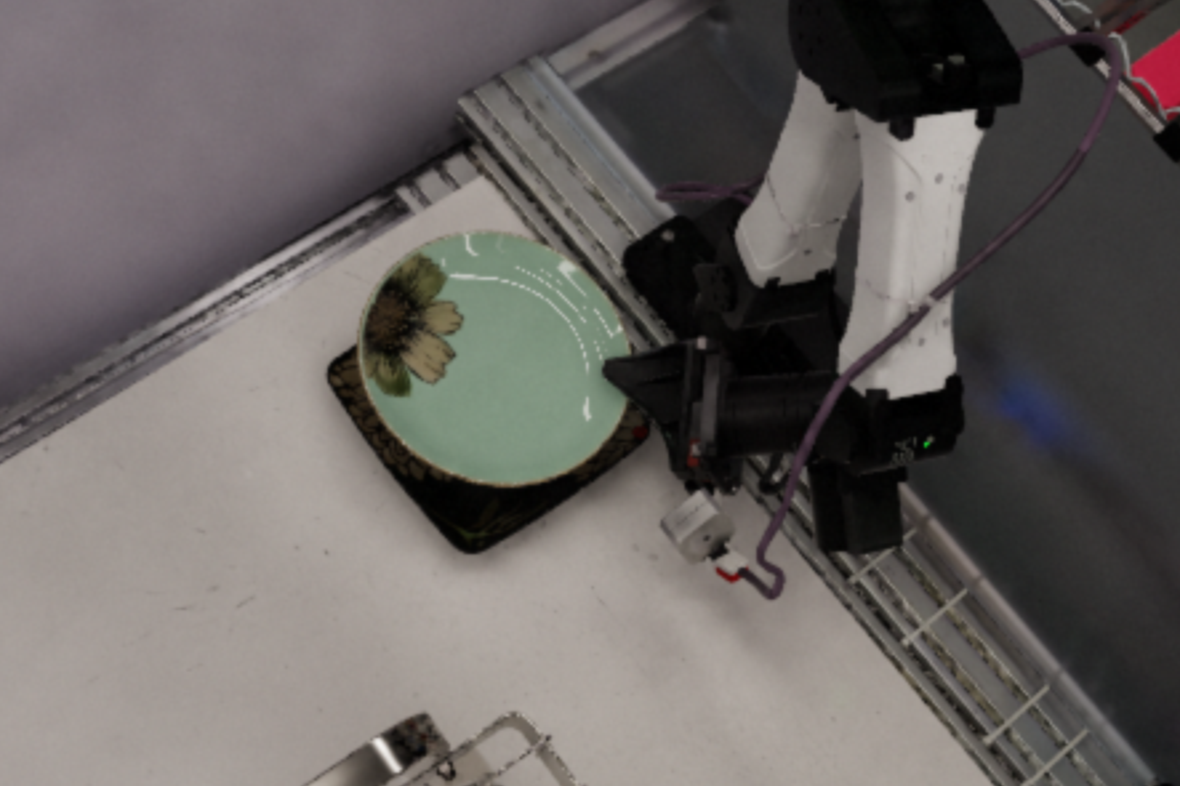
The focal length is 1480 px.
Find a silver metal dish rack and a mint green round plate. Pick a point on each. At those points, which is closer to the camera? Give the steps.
Silver metal dish rack: pixel (411, 750), depth ~ 66.8 cm
Mint green round plate: pixel (494, 323), depth ~ 111.0 cm
Depths: 66.8 < 111.0
Answer: silver metal dish rack
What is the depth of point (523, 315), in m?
1.118
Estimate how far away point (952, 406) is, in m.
0.948
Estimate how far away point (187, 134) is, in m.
1.030
